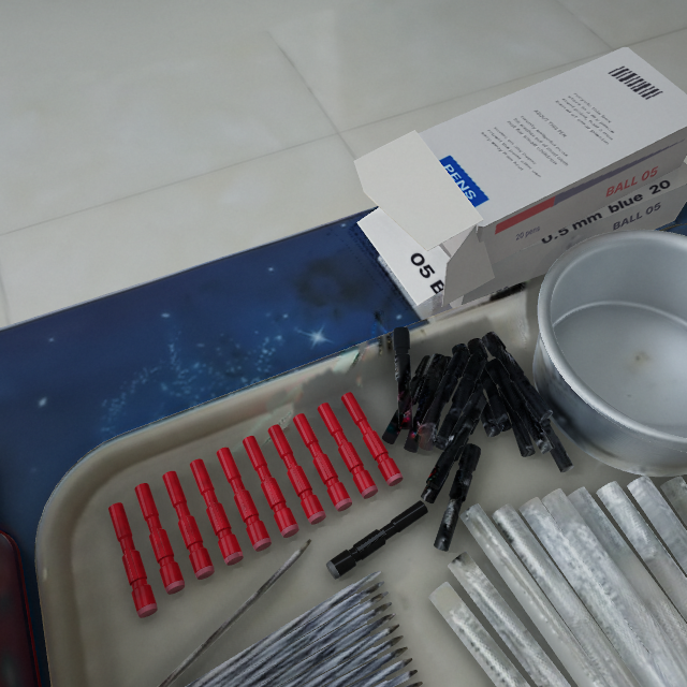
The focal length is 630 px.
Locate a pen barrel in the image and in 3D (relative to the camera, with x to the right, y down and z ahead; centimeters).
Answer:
[541, 519], at (8.2, 7.3, 26.2)

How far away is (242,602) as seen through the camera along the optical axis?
0.253 m

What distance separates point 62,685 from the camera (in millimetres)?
225

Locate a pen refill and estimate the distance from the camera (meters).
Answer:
(345, 607), 0.249 meters

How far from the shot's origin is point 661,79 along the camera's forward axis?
0.330m

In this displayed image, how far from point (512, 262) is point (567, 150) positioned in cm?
5.8

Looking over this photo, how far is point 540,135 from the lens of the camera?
0.305m

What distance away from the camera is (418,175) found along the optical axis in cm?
29.1

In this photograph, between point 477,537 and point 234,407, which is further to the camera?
point 234,407

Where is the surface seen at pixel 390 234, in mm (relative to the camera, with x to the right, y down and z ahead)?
(24, -55, 323)

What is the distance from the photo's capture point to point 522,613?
9.88 inches

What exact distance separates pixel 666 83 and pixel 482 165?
121 mm

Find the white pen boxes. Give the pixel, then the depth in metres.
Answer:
(567,136), 0.305 metres

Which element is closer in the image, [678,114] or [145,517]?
[145,517]

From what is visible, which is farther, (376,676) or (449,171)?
(449,171)

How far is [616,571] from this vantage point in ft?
0.823

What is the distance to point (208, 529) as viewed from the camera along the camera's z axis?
0.269 meters

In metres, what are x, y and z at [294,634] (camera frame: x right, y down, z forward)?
(-0.019, 0.112, 0.244)

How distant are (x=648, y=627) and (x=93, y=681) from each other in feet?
0.681

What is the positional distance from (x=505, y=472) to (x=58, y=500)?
0.191 metres
